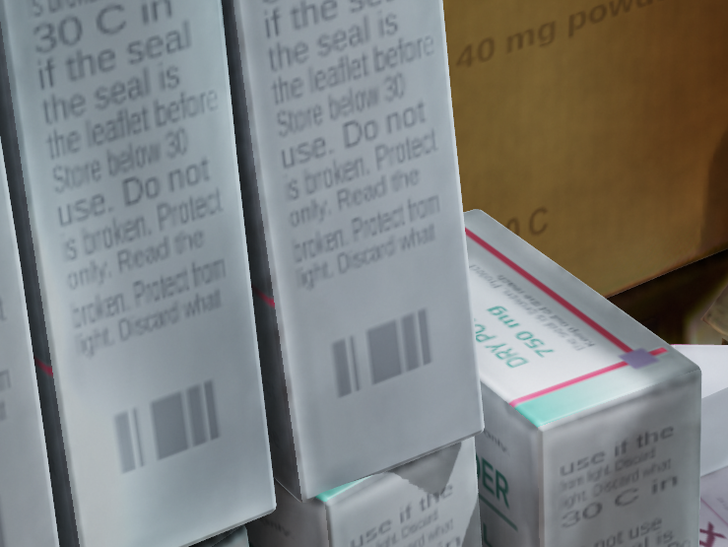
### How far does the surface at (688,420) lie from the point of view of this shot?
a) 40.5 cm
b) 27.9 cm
a) 40.5 cm

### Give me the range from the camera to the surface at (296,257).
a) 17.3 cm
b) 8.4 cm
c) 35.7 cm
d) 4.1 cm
c) 35.7 cm

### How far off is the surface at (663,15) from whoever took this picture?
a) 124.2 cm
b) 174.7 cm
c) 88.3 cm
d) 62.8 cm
a) 124.2 cm

